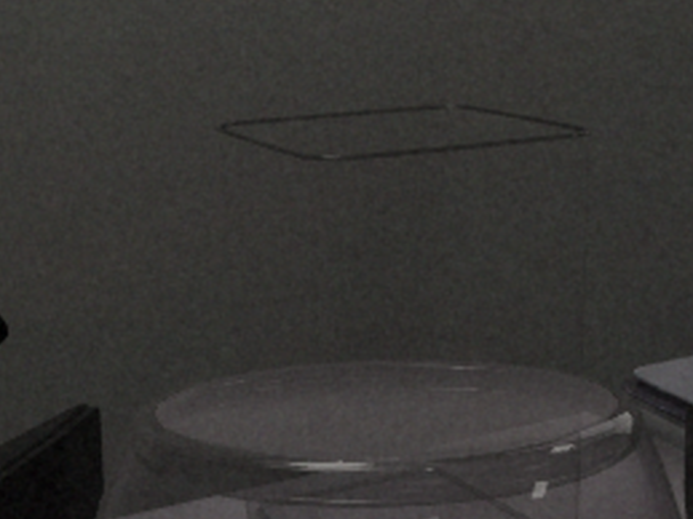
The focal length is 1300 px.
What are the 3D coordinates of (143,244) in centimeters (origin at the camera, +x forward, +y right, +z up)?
(131.3, -19.7, 1.5)

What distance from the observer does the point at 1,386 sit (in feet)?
4.225

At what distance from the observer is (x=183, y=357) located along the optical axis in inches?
53.22

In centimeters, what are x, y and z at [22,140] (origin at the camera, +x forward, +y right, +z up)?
(125.1, -29.7, 11.0)

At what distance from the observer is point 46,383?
1.304 meters

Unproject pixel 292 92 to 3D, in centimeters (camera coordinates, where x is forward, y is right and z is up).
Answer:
(134.1, -5.3, 17.0)

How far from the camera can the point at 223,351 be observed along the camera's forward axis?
136.7cm

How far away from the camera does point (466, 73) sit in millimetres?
1413

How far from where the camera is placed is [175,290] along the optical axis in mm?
1335

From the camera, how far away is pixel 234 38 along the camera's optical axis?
1.307m

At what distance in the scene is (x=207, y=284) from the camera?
1.347 m

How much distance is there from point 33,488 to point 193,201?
3.899 feet

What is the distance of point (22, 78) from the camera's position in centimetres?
124.0
